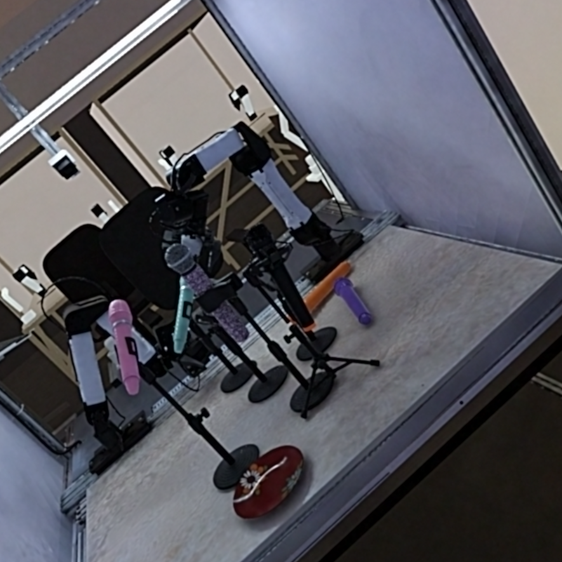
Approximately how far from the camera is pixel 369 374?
1238 millimetres

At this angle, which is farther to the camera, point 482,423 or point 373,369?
point 373,369

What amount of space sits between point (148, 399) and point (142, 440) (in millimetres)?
203

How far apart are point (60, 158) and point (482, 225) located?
111.1 cm

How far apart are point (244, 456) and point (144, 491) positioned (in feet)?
1.087

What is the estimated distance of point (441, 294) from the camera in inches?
51.32

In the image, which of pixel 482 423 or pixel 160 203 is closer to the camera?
pixel 482 423

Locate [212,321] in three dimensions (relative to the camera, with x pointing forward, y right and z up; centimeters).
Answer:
(137.9, -15.2, -9.0)

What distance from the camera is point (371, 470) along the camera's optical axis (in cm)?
105.6

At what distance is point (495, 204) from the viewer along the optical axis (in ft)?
4.214

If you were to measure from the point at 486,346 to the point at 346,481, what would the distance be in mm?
336

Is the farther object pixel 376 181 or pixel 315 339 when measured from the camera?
pixel 376 181

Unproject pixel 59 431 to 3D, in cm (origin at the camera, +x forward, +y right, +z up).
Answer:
(217.3, -77.4, -52.6)

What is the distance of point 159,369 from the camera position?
170.2cm

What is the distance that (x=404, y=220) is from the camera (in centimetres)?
179.5

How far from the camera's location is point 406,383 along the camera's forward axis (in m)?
1.138

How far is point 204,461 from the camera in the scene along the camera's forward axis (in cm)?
138.0

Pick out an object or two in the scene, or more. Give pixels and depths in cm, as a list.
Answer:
- pink microphone [122, 321]: 120.9 cm
- black microphone [282, 281]: 125.7 cm
- black stand [238, 377]: 157.9 cm
- dark red round plate [281, 465]: 117.4 cm
